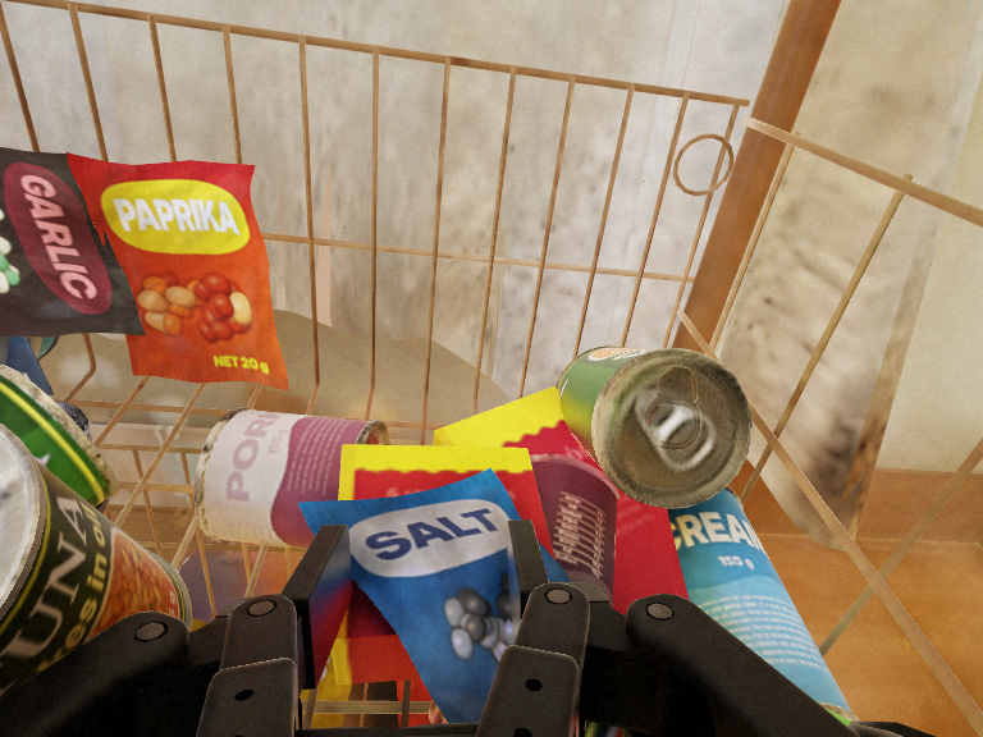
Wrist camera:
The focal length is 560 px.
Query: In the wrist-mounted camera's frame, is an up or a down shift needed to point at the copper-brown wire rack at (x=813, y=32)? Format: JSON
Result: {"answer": "up"}
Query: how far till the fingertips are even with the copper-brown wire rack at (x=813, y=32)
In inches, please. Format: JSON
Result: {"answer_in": 3.8}
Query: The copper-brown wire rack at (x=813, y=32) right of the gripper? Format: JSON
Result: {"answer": true}
